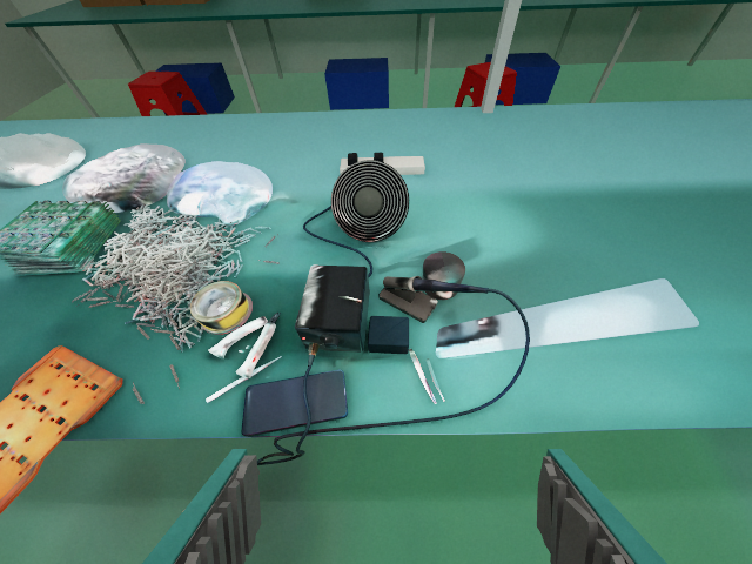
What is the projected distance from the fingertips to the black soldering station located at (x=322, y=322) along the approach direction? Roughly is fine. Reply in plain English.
16 in more.

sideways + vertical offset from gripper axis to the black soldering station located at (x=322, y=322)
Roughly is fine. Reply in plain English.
Move the gripper 4 in to the left and 3 in down.

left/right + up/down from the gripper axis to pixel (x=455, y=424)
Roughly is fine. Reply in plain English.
The alignment correction needed for pixel (x=455, y=424) in gripper coordinates is 4 in to the right and 9 in down.

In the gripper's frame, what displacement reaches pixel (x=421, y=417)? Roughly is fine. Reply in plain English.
In the gripper's own frame, the offset from the fingertips to pixel (x=421, y=417) is 2 in to the right, 9 in down and 15 in forward.

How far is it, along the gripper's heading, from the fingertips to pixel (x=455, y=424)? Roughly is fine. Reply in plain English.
14 in forward.

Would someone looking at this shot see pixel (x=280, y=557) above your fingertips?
No.

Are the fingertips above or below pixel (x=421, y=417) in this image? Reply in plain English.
The fingertips appear below pixel (x=421, y=417) in the image.

